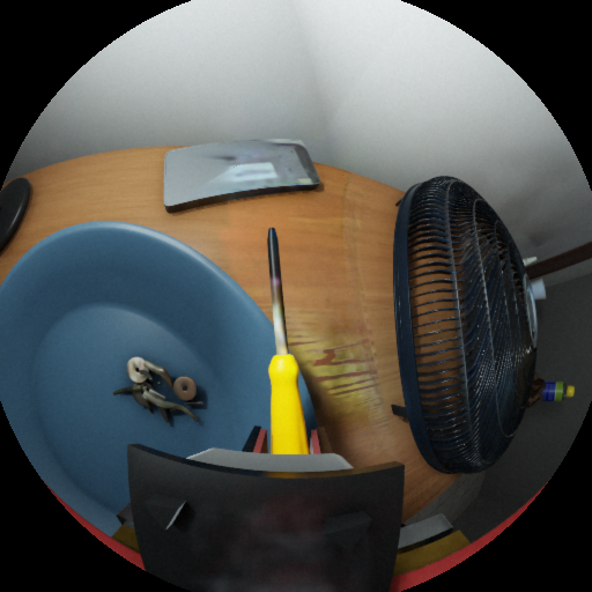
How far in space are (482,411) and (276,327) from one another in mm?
223

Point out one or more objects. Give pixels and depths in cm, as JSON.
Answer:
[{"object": "black fan", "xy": [513, 346], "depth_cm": 15.1}, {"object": "grey phone", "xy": [296, 169], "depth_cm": 20.1}, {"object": "yellow handled screwdriver", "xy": [280, 376], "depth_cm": 7.9}]

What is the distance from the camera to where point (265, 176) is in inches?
7.32

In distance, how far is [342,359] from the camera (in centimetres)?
18.7

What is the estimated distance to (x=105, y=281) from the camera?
0.380 feet

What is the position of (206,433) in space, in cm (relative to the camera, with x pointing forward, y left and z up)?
(13.1, 6.8, -10.4)

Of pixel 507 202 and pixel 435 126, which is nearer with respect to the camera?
pixel 435 126

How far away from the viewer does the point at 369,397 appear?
0.19 m

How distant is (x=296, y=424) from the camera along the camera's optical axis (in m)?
0.08

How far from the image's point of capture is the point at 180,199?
6.01 inches

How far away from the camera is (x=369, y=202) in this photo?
0.25m

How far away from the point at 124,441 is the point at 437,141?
0.53m

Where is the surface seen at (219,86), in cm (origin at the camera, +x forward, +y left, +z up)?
(16.2, 9.4, 25.6)

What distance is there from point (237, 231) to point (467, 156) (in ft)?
1.36

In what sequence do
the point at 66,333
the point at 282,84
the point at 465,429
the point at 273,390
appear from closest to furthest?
the point at 273,390 → the point at 66,333 → the point at 465,429 → the point at 282,84

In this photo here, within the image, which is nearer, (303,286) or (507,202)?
(303,286)

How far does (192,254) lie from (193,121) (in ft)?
0.83

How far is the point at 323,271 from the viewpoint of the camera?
19.9 cm
